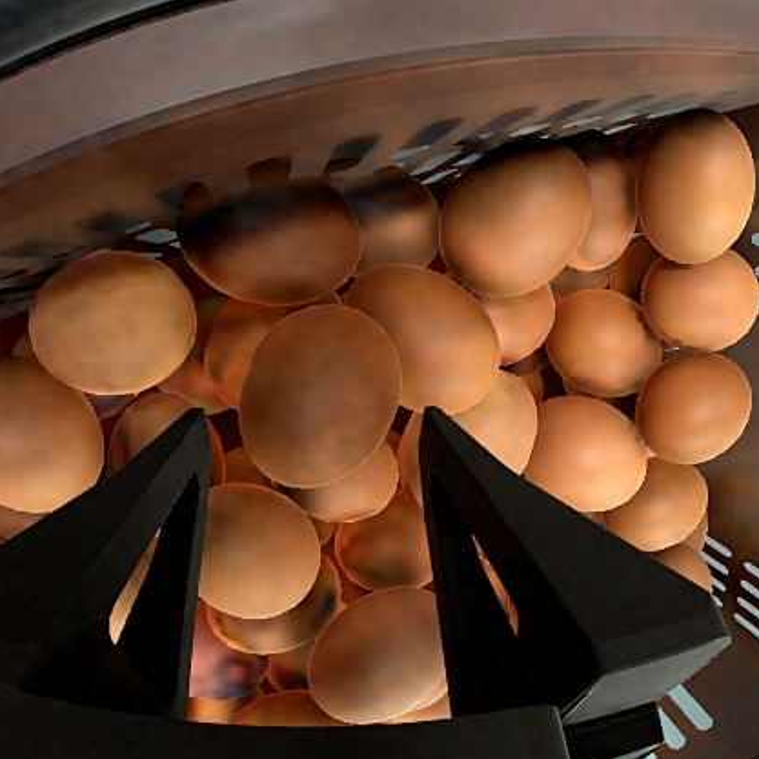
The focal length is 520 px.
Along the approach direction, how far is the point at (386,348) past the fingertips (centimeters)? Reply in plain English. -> The fingertips would draw level with the point at (386,348) after a forward move of 1.2 centimetres.
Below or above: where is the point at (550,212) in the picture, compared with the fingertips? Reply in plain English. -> In the picture, the point at (550,212) is above the fingertips.
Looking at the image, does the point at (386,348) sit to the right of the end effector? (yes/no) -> yes
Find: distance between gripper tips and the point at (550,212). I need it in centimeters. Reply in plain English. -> Right now, the point at (550,212) is 8.2 centimetres from the gripper tips.
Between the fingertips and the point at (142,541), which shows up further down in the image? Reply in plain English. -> In the image, the point at (142,541) appears further down.
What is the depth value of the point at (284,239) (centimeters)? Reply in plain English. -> The distance between the camera and the point at (284,239) comes out to 12.0 centimetres.
